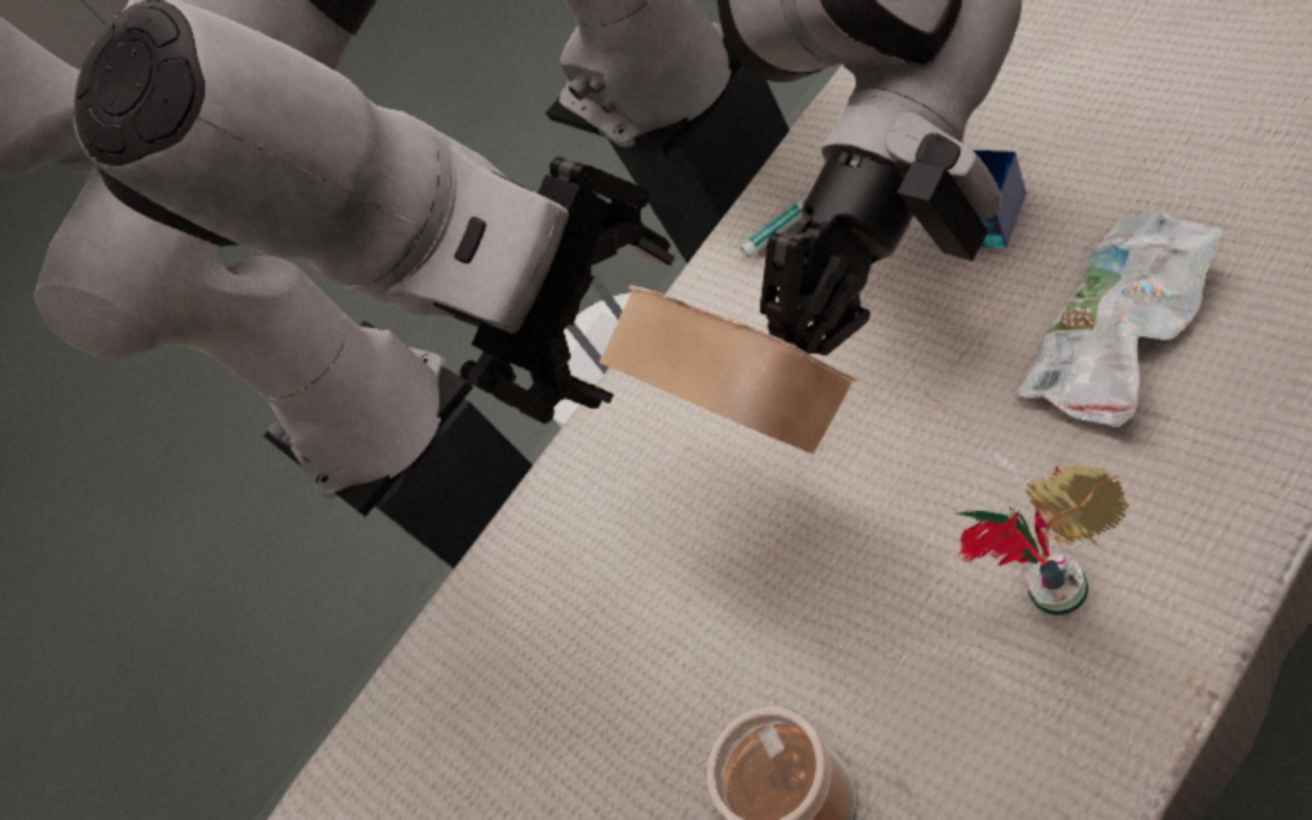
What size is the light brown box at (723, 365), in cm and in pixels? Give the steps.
True size ≈ 15.9 cm
Edges: (618, 320), (835, 413)
Apparent size = √((835 - 618)² + (413 - 320)²) = 236 px
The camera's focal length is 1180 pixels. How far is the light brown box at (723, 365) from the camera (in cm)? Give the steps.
Depth = focal length × true size / apparent size = 1180 × 15.9 / 236 = 79.5 cm
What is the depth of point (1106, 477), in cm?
66.9
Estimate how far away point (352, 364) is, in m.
1.111
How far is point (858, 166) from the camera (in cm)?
82.5
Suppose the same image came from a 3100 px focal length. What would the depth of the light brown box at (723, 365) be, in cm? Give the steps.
Depth = focal length × true size / apparent size = 3100 × 15.9 / 236 = 208.9 cm
